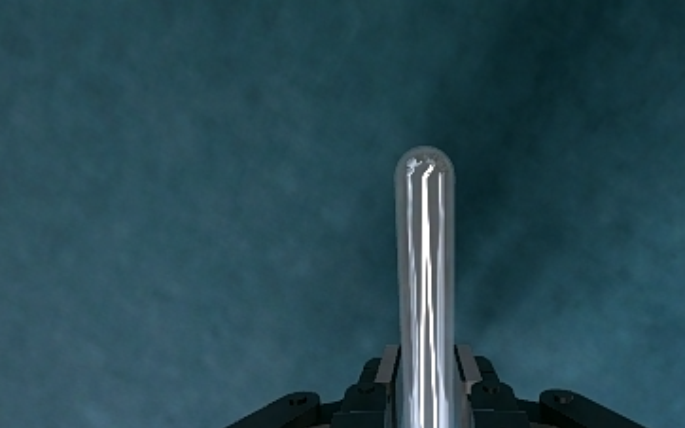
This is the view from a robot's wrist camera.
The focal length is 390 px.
[request] Compute the depth difference, point column 127, row 343 minus point column 262, row 152. Report lengths in metres. Digits only.
[reply] 0.028
[request] Is the separation between point column 523, row 267 and the camera under 0.3 m? Return a boolean.
[reply] True
[request] What's the depth of the empty glass test tube at column 417, row 281 in this frame (metres)? Digits only.
[reply] 0.125
[request] Point column 40, row 69 is how far from the camera (metres)? Digits only.
[reply] 0.190
[request] Which lies at a shorter distance from the camera: point column 322, row 97 or point column 281, row 415?
[reply] point column 281, row 415
[request] What's the camera's distance to point column 333, row 27 (metres)? Digits only.
[reply] 0.163
[request] Estimate, in the real 3D scene, the distance from point column 40, row 69 to the empty glass test tube at column 417, row 281. Report lengths in metres. Digits only.
[reply] 0.170
